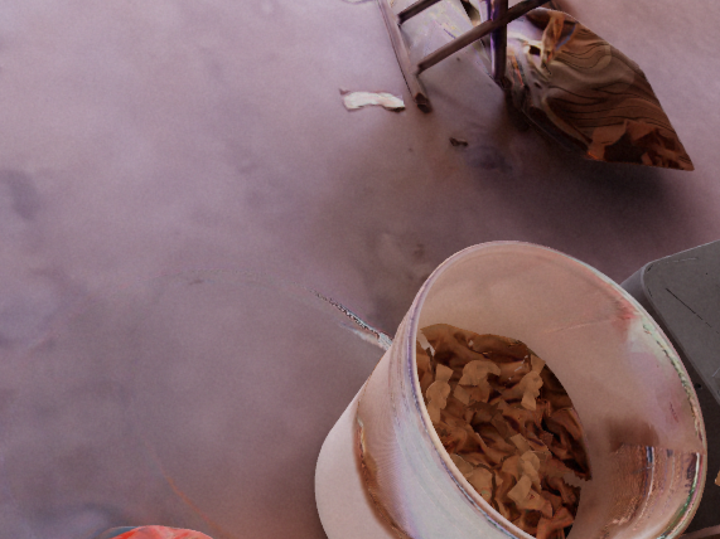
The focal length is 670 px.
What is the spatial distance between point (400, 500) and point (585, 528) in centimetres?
21.5

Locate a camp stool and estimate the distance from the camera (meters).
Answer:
(484, 18), 1.405 meters

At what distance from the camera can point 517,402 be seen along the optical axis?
2.487 ft

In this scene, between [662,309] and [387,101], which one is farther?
[387,101]

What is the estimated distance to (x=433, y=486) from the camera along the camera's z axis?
0.546m

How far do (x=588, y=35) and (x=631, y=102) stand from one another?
0.587 ft

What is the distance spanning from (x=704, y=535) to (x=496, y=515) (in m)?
0.214

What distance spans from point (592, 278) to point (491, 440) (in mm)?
204

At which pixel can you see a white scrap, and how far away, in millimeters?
(357, 102), 1218 millimeters

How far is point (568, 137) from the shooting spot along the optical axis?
129.4 centimetres

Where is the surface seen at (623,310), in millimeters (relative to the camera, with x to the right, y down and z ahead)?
(269, 42, 681)

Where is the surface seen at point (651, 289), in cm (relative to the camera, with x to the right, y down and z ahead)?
(37.4, 2.5, 85.5)

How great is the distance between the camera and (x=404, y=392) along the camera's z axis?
0.559 m

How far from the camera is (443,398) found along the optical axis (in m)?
0.699

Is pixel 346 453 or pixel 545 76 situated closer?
pixel 346 453

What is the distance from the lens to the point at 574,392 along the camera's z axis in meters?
0.764

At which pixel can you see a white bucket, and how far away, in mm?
(626, 382), 702 mm

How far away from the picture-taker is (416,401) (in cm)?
52.4

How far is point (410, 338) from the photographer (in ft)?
1.810

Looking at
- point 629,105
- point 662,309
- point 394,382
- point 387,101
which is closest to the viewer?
point 394,382
